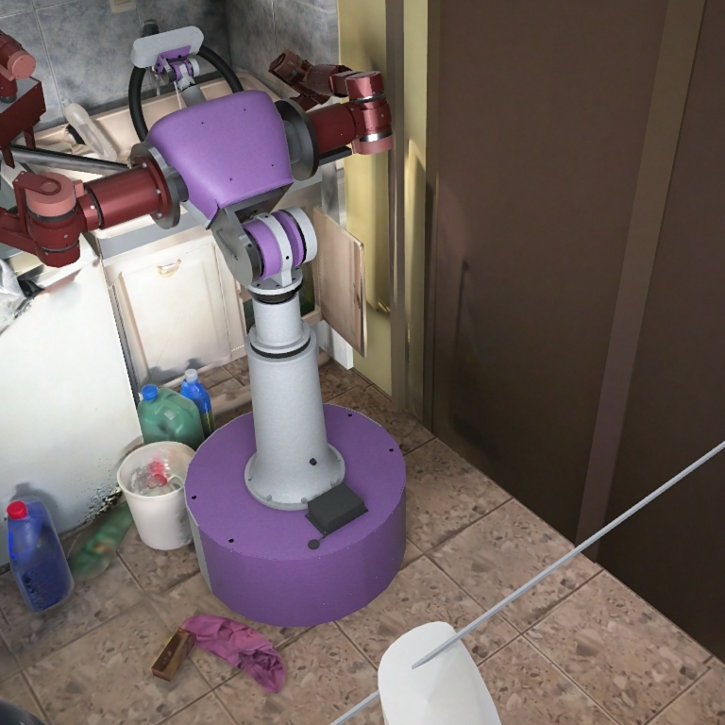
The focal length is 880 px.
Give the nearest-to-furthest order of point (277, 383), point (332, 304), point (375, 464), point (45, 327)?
point (277, 383) < point (45, 327) < point (375, 464) < point (332, 304)

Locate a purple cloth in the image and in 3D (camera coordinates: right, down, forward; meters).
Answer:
[243,644], at (-0.292, 0.689, 2.153)

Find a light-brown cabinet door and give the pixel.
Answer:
[340, 298]

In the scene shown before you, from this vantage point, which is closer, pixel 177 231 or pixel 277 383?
pixel 277 383

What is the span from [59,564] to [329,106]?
4.323ft

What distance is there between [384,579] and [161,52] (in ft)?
4.37

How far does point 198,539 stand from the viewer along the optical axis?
2.14 m

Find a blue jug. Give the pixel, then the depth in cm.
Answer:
(39, 558), 218.0 cm

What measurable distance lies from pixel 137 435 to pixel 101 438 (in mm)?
121

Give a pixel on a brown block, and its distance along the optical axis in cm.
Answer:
[185,643], 215.6 cm

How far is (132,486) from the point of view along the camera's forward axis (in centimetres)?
244.9

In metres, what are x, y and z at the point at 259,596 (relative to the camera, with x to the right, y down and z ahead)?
(-0.247, 0.558, 2.102)

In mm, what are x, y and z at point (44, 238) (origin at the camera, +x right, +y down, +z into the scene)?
(-586, -229, 1625)

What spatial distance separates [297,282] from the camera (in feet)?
6.04

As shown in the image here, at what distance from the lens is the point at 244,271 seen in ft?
5.84

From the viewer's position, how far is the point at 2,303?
6.394 ft

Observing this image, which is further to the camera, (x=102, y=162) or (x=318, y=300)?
(x=318, y=300)

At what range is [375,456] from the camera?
2263 mm

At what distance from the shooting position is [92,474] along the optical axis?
7.921ft

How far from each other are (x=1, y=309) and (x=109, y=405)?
47.5 cm

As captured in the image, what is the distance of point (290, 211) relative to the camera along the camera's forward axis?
5.924 feet

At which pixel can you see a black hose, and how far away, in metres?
(134, 88), 2.570 metres
